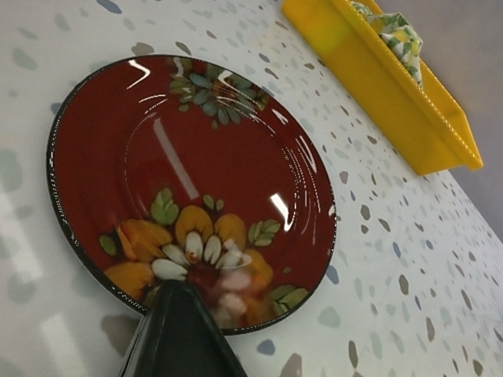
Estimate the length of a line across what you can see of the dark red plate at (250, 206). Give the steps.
Real size ≈ 15.1 cm
Edges: (45, 157), (336, 228)
Size in the image = sqrt((336 - 45)^2 + (228 - 157)^2) = 300 px
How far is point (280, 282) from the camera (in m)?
0.101
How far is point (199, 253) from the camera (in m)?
0.093
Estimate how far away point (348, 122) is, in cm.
26.0
